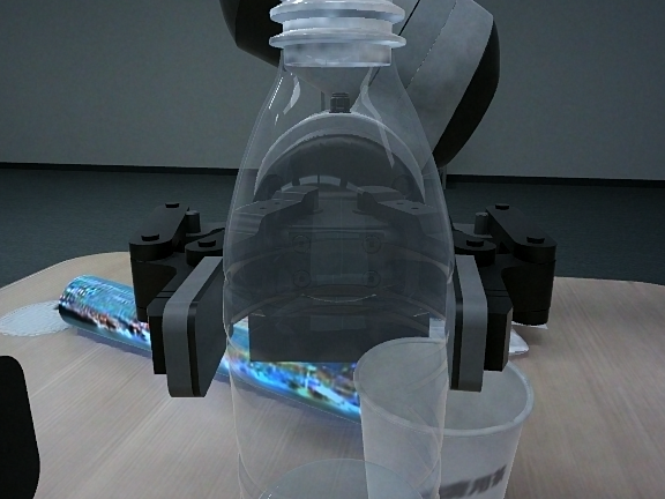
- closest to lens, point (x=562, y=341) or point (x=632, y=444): Point (x=632, y=444).
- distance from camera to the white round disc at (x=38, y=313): 487 mm.
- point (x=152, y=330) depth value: 118 mm.
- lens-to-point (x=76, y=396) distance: 357 mm.
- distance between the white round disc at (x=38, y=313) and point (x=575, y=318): 475 mm.
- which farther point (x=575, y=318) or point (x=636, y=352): Point (x=575, y=318).
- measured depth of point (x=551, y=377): 374 mm.
